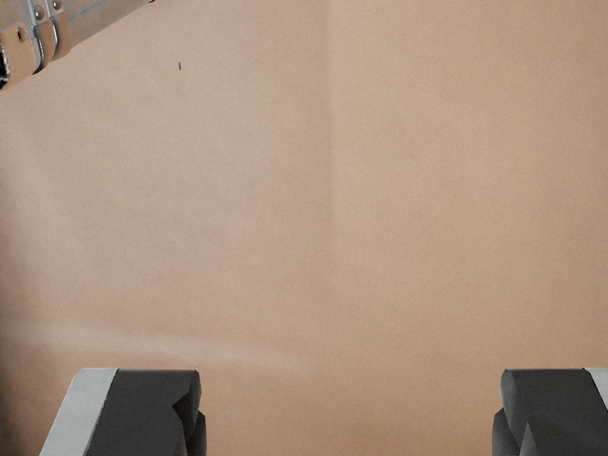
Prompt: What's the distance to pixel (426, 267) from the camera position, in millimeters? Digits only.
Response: 432

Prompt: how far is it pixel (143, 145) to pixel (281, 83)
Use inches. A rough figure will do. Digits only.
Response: 4

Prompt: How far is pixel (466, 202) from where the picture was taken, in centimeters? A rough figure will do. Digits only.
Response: 40

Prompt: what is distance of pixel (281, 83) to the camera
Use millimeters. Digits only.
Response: 390

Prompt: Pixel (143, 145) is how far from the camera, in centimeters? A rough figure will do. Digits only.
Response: 43

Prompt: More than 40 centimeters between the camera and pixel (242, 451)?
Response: yep

